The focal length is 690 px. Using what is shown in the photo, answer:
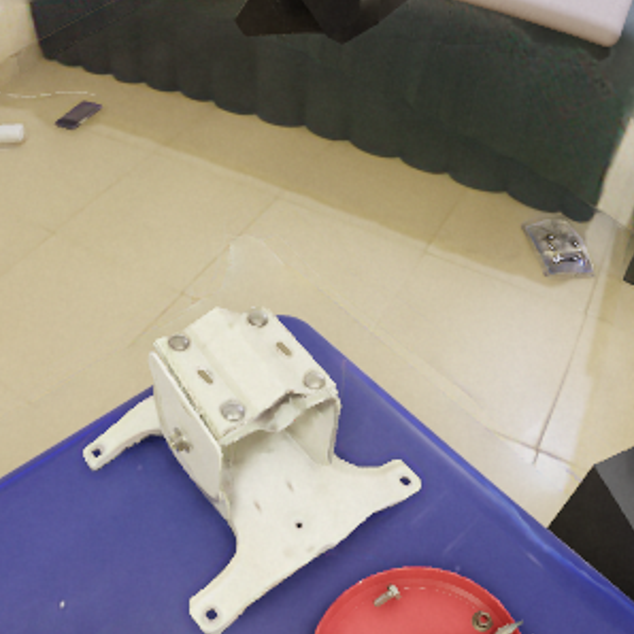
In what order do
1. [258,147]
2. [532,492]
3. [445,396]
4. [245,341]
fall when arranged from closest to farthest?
[245,341] < [532,492] < [445,396] < [258,147]

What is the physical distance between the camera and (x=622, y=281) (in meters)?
1.625

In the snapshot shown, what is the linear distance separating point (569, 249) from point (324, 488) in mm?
1398

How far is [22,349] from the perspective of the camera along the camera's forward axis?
1399 mm

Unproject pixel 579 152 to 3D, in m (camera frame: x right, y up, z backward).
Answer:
(0.725, 0.443, -1.772)

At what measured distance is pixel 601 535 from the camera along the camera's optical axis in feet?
1.580

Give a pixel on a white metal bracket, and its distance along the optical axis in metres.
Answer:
(241, 384), 0.371 metres

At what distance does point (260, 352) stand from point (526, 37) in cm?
164.2

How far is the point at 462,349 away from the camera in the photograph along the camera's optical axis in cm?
146.3

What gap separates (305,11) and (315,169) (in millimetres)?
1603

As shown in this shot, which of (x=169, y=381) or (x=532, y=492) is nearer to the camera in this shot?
(x=169, y=381)

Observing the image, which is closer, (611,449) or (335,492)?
(335,492)

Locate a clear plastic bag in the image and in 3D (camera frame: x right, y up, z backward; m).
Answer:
(562, 254), at (0.611, 0.150, -1.643)

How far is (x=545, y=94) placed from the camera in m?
1.761

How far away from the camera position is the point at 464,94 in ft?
6.317

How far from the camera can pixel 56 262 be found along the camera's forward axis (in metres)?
1.579

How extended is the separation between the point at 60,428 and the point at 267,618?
3.286 feet

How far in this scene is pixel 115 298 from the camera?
151.2cm

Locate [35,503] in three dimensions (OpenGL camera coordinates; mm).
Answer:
(-190, -129, -433)
